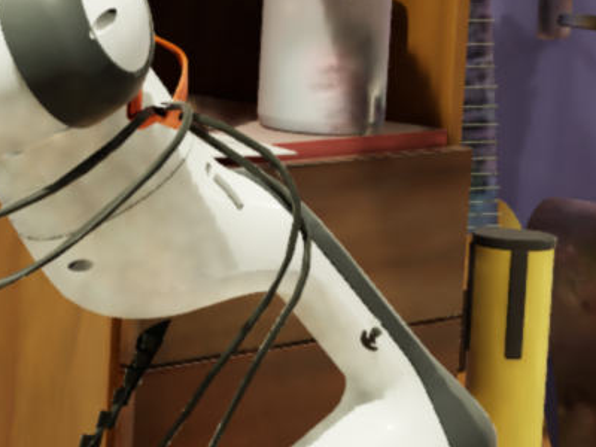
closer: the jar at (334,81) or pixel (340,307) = Pixel (340,307).
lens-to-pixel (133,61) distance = 1.53 m.
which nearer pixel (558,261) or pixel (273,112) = Pixel (273,112).
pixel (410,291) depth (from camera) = 2.14 m.
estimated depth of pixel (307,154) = 2.06 m.
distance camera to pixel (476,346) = 2.43 m.
